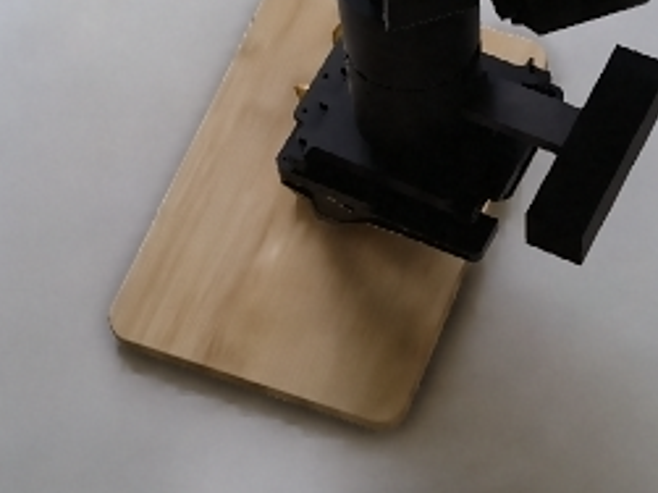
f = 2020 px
Q: Say whether the surface at x=349, y=166 sits closer to the lens than the surface at x=87, y=127 does.
A: Yep
Q: Say whether the surface at x=61, y=9 sits closer to the lens than the surface at x=355, y=90 does.
A: Nope
Q: Give the depth of the surface at x=334, y=315 relative to the camera. Use centimeters.
A: 95.7 centimetres
Q: Is the surface at x=651, y=460 more than 40 centimetres from where the picture was taken?
A: Yep
Q: The surface at x=302, y=163: less than 50 centimetres from camera?
A: Nope
